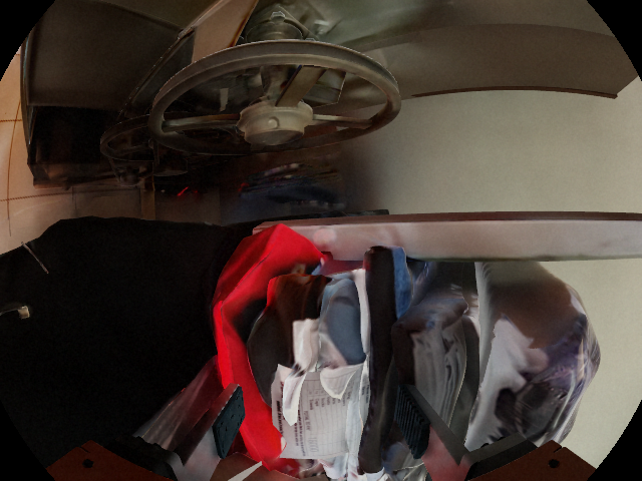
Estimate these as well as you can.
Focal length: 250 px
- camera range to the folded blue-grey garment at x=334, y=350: 13.2cm
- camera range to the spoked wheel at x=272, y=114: 27.4cm
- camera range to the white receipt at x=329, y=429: 13.7cm
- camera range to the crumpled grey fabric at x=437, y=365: 11.0cm
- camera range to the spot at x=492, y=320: 13.9cm
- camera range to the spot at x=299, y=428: 13.4cm
